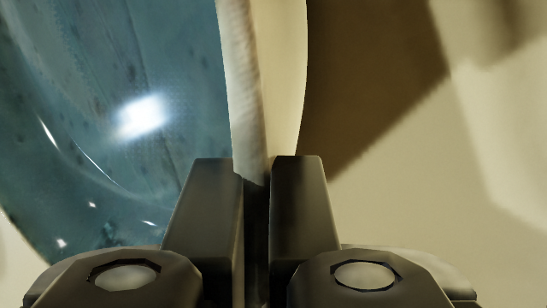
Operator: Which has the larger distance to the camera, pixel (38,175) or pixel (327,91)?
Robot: That would be pixel (38,175).
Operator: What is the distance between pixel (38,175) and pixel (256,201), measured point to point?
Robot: Roughly 15.6 centimetres in a straight line.
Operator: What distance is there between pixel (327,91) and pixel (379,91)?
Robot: ~1.3 centimetres
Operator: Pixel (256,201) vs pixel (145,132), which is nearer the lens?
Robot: Pixel (256,201) is closest.
